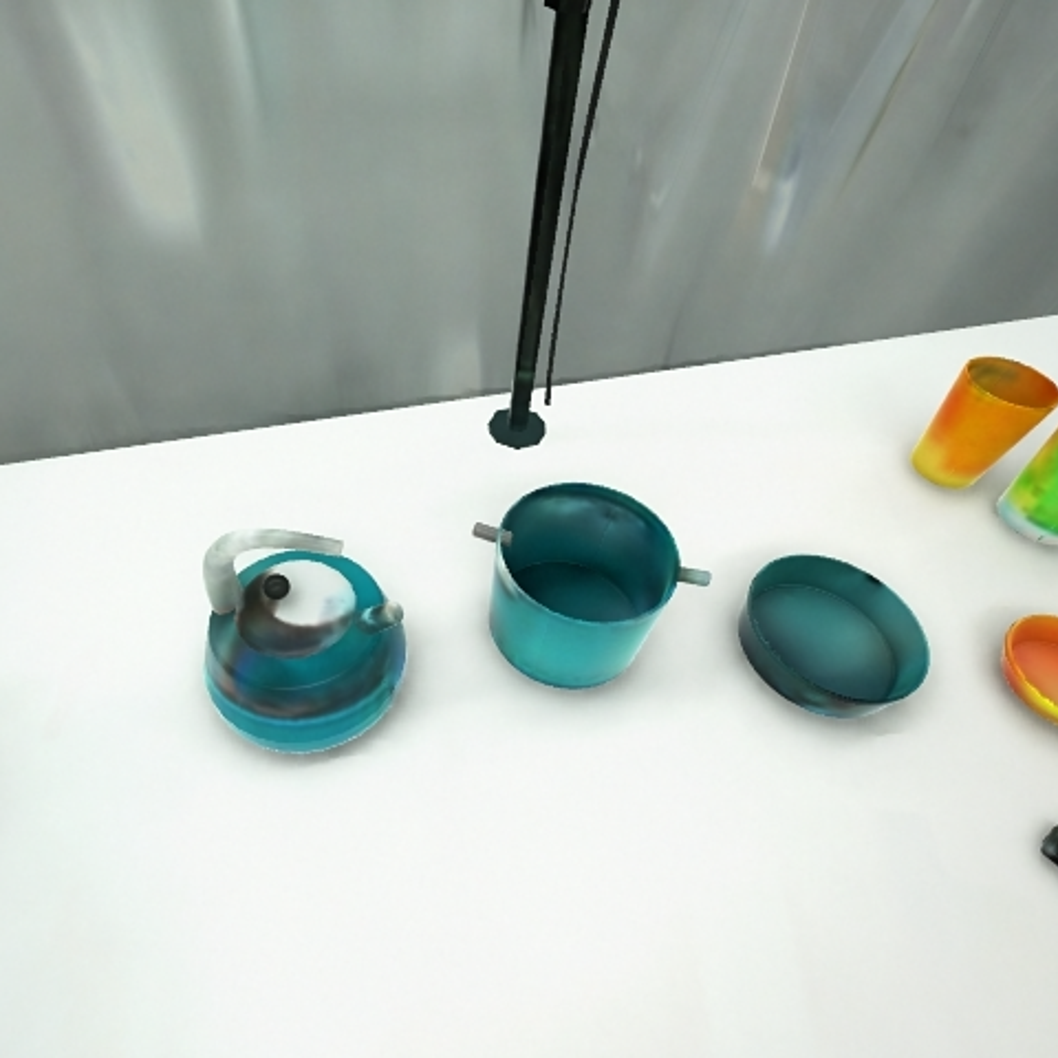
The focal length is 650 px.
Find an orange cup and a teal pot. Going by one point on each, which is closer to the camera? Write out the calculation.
Orange cup: pixel (1015, 397), depth ≈ 50.9 cm
Teal pot: pixel (620, 563), depth ≈ 43.7 cm
Depths: 43.7 < 50.9
Closer: teal pot
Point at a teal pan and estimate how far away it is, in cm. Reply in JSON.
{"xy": [860, 638], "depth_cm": 43.4}
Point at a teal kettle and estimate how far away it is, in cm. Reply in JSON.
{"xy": [360, 682], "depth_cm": 35.1}
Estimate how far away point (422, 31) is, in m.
0.711
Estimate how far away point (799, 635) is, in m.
0.433
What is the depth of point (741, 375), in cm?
62.3
